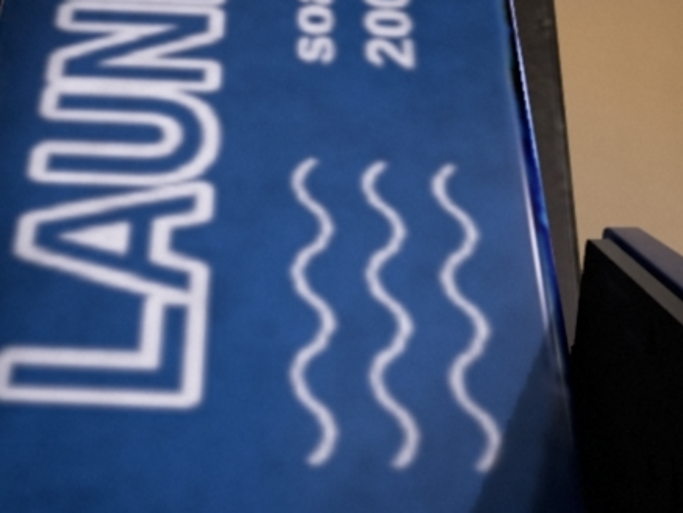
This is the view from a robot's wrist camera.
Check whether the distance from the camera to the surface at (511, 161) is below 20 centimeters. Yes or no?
Yes

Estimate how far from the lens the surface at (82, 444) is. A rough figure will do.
About 8 centimeters.

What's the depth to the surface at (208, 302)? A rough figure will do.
Around 8 centimeters.

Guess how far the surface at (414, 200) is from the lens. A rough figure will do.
Roughly 9 centimeters from the viewpoint.

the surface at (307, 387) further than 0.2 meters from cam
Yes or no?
No

